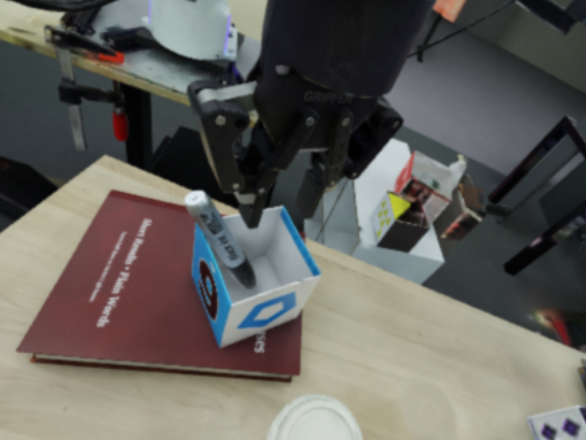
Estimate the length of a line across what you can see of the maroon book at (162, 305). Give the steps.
Actual size ~ 19.7 cm
Edges: (157, 372), (170, 202)
Size in pixels = sqrt((170 - 157)**2 + (372 - 202)**2) = 170 px
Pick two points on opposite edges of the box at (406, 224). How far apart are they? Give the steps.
Actual size ~ 17.6 cm
Edges: (371, 215), (428, 230)
Size in pixels = sqrt((428 - 371)**2 + (230 - 215)**2) = 59 px
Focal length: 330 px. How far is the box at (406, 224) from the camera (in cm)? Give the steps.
Depth = focal length * actual size / size in pixels = 330 * 17.6 / 59 = 98.4 cm
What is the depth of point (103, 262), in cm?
33.7
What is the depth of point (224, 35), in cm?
66.8
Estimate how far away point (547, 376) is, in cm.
52.0
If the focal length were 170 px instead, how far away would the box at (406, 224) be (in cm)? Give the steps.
Depth = focal length * actual size / size in pixels = 170 * 17.6 / 59 = 50.7 cm
